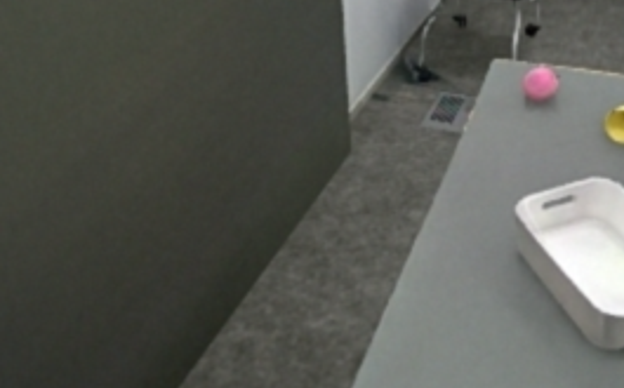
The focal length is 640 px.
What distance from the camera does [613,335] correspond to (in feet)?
2.938

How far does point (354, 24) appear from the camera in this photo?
271.2cm

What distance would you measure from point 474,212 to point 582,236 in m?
0.199

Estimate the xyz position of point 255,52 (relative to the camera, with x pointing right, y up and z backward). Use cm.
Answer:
(-15.3, 41.0, -184.7)

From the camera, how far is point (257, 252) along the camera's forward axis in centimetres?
214.9

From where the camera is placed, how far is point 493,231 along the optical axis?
1146 mm

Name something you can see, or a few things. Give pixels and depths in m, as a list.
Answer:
- white plastic bin (618, 306): 0.981 m

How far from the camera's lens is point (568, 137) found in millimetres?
1352

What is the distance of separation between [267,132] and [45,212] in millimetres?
835

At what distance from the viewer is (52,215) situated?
132.4 cm

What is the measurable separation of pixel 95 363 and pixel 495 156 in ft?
3.296

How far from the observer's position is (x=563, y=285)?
95.4 centimetres

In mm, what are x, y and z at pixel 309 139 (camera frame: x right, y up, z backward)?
(4, 200, -2315)

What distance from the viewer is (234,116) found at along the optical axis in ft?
5.991

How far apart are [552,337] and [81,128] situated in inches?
37.93
